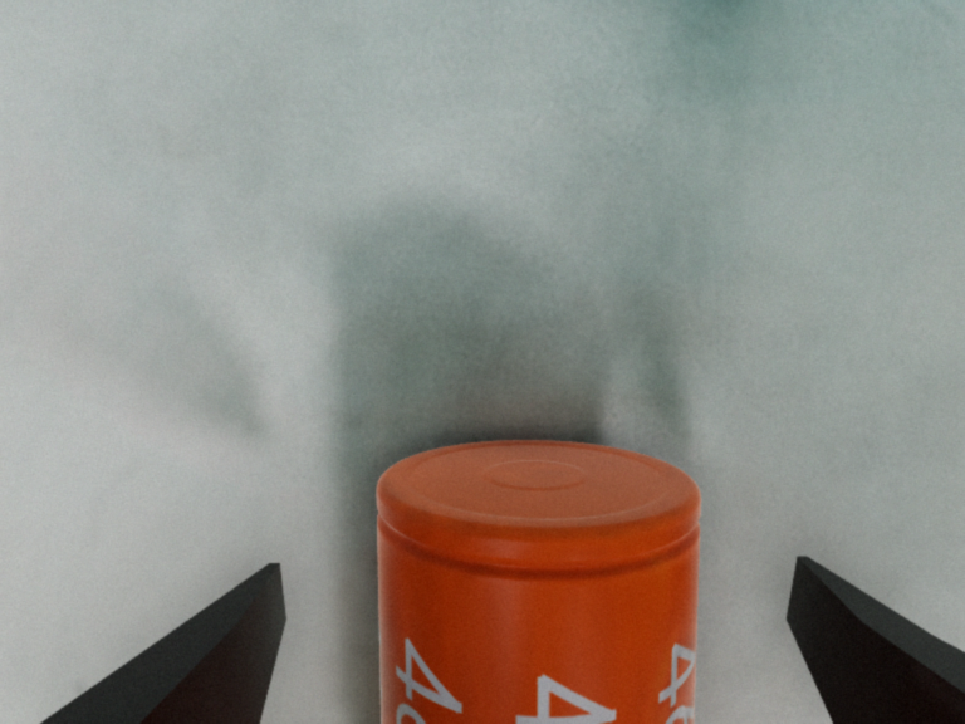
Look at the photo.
- wrist view, fingers at the surface at <635, 249>, up or down?
= up
- Does the surface at <963, 148> lie closer than 9 in to the tips of the claw? (yes/no)
= yes
- Tell me the along-axis distance from the gripper's tips to the surface at <915, 526>. [inches] A rough figure will do. Number only.
= 1
- Is the surface at <635, 249> to the gripper's left or to its right?
= right
- What's the depth to the surface at <635, 249>, in inches? A rough figure will do. Number only.
= 4
- How far should you strafe to line up with the surface at <915, 526>, in inches? A rough figure will do. Number only. Use signs: + is left.
= -3
